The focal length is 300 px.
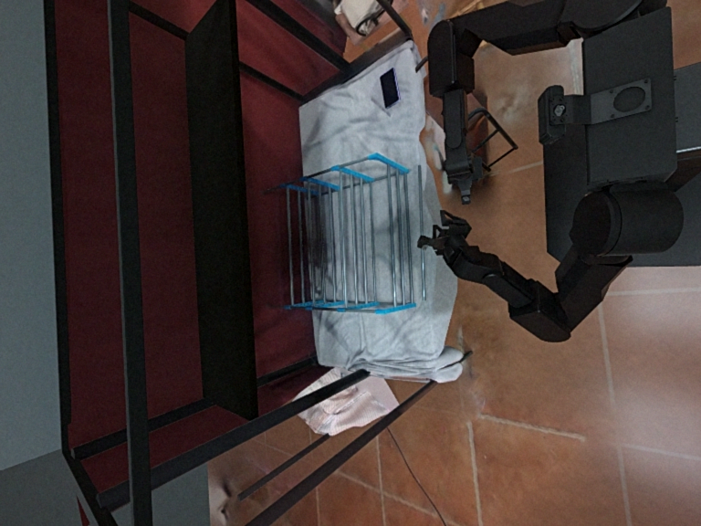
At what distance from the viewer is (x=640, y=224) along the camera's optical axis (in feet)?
1.644

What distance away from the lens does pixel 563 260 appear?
2.261 ft

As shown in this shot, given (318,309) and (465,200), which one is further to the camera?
(318,309)

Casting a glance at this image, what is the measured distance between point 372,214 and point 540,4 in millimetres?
873

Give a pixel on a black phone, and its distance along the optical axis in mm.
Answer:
(387, 78), 1322 mm

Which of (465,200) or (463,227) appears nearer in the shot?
(463,227)

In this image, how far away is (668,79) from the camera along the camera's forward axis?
0.477 meters

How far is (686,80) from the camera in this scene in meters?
0.542

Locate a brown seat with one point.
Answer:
(475, 110)

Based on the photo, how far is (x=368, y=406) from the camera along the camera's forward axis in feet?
5.424

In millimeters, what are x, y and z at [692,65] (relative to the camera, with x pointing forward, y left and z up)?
(538, -608, 351)

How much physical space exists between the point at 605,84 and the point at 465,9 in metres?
1.402

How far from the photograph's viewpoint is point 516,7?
653 millimetres

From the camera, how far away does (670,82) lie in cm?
47.6

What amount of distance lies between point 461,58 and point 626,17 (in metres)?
0.344

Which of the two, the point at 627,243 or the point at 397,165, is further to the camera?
the point at 397,165

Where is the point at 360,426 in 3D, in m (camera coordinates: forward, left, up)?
(1.655, -0.052, -0.891)

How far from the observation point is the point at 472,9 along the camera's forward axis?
60.19 inches

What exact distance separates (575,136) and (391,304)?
933 millimetres
